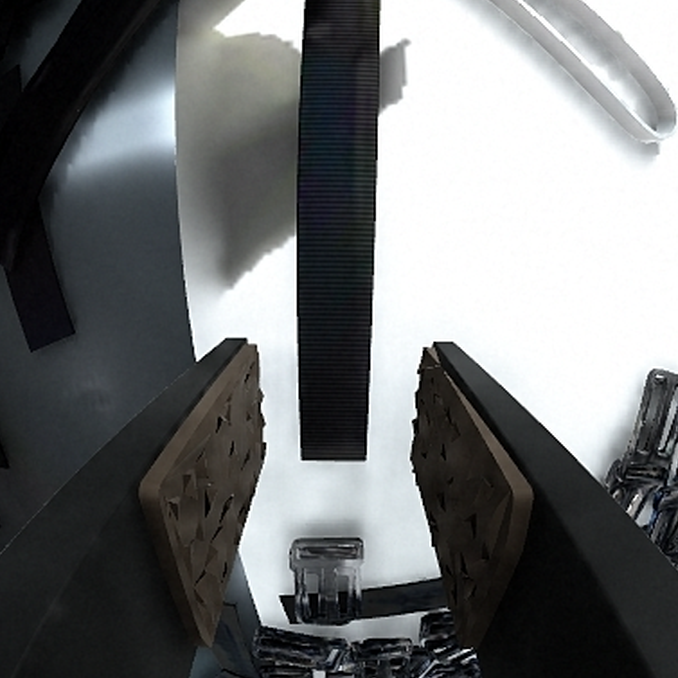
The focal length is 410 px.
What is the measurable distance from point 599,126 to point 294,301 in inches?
3.52

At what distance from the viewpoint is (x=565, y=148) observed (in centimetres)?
8.2

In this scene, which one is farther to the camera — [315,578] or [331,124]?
[315,578]

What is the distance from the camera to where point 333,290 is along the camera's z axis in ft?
0.297

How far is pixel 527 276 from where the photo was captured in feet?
0.299

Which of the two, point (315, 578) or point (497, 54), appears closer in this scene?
point (497, 54)

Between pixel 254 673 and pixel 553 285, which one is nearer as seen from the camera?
pixel 553 285

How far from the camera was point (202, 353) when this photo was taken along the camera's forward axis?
9.7cm

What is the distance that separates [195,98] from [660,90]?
11.5 centimetres

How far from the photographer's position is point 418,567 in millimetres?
115

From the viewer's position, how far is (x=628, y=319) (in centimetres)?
9.3

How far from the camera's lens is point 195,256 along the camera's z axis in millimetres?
91

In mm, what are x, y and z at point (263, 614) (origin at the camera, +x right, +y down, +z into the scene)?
(-29, 97, 122)

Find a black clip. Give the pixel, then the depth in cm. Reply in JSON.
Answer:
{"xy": [677, 502], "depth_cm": 10.3}

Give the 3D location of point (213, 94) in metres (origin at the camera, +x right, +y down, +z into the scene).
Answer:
(-0.029, -0.057, 0.081)

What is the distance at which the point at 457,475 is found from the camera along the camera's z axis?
4.6 cm

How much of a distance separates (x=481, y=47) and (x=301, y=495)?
0.125m
